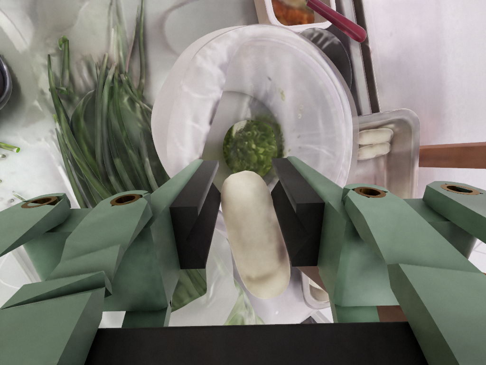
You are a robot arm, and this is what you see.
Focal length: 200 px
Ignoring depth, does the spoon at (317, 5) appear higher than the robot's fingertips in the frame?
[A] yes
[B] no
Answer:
A
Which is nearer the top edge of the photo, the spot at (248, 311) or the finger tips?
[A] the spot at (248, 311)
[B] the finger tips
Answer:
B
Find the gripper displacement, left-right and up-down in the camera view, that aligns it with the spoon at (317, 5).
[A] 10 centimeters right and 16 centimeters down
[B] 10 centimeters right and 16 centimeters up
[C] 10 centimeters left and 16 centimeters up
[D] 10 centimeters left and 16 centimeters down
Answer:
B
